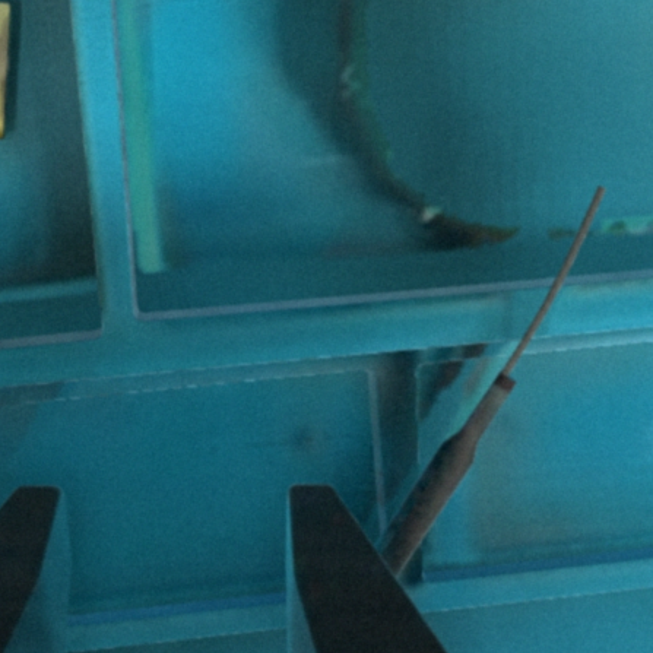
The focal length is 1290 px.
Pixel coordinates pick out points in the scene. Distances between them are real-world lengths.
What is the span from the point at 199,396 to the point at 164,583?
0.023m

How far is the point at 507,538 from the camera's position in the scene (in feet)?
0.515

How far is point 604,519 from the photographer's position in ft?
0.519

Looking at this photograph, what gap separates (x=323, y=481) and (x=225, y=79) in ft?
0.157

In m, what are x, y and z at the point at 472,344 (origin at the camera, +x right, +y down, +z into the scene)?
(0.017, 0.002, 0.151)

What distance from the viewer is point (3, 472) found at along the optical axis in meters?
0.148

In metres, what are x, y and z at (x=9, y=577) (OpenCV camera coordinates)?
(-0.025, 0.020, 0.101)

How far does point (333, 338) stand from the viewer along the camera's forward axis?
14.2 cm

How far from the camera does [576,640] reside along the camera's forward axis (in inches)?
6.26

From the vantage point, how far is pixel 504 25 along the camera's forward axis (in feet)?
0.500

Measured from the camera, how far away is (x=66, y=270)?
148mm

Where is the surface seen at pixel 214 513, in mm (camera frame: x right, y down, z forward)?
(-13, 22, 152)

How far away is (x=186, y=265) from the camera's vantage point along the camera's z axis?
0.149 m

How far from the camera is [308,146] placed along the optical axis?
150 mm
